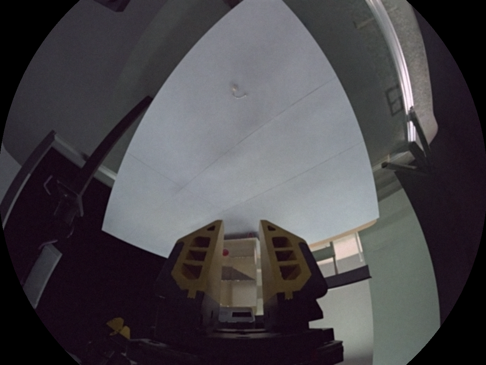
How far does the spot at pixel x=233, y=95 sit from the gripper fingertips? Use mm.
Around 112 mm, I'd say.
